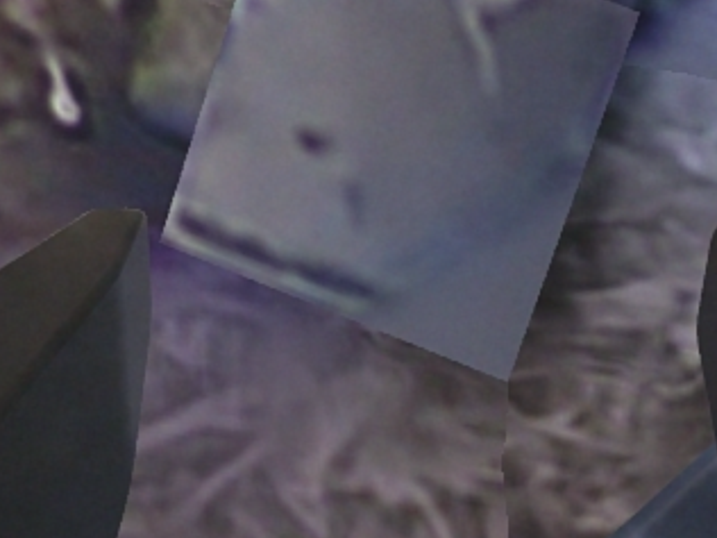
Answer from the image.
Can you tell me which is farther away, pixel (23,157) or the grey square seen at (418,57)? Format: JSON
Answer:
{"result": "pixel (23,157)"}
Depth reading at pixel (130,371)? (Unit: inches) Format: JSON
Answer:
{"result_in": 4.0}
how far apart pixel (613,103) and the grey square seen at (418,57)
(Unit: inches) Format: JSON
Answer:
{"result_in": 2.2}
How far does the camera sit from pixel (681,171)? (Unit: inches) Format: JSON
Answer:
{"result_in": 14.7}
Determine whether pixel (613,103) is located at a distance greater than 10in from the camera. Format: JSON
Answer:
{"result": true}
Which of the two, pixel (327,64) or pixel (234,414), is further from the camera? Format: JSON
Answer:
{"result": "pixel (234,414)"}
